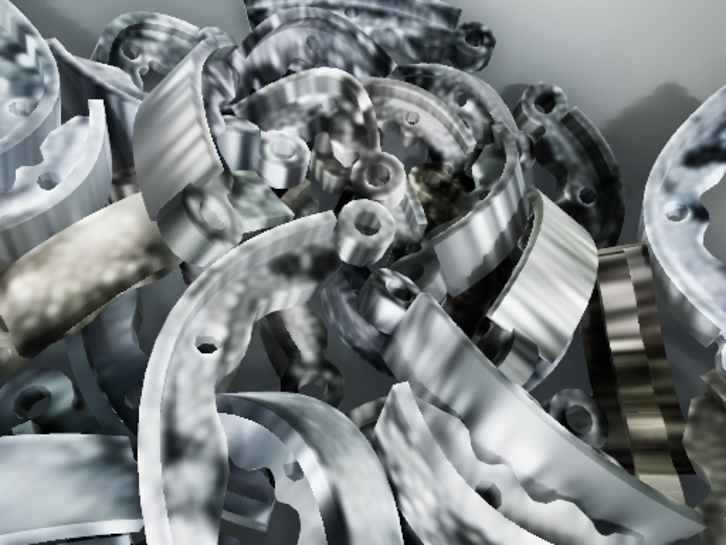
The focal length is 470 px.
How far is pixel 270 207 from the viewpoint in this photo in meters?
0.129

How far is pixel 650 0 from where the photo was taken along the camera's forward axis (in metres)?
0.162

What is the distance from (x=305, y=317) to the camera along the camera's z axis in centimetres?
13.2

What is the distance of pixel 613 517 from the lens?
9.6cm

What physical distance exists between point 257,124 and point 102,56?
0.053 m

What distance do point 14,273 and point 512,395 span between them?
0.362 ft

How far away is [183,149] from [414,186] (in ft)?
0.285

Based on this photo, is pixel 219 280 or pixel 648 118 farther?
pixel 648 118

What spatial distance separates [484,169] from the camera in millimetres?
158

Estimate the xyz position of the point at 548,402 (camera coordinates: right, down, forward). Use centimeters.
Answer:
(5.1, 3.6, 13.0)

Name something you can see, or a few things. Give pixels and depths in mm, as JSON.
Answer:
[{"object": "curved metal casting", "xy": [593, 206], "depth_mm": 156}]

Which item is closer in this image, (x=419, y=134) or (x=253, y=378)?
(x=253, y=378)

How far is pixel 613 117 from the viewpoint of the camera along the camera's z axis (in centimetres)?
17.1

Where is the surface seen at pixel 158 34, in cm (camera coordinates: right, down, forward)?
(-7.2, -8.4, 16.5)

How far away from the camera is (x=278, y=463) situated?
0.097 m

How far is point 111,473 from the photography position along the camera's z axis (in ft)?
0.291

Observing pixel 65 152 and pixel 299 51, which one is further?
pixel 299 51
